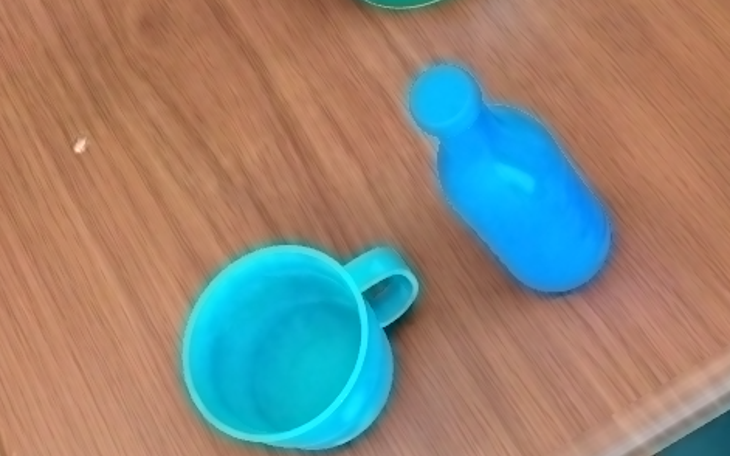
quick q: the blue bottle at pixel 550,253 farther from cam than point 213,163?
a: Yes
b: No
b
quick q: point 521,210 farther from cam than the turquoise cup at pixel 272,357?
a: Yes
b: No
b
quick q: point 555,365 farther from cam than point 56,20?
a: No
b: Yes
a
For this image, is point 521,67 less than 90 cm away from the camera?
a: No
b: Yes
b
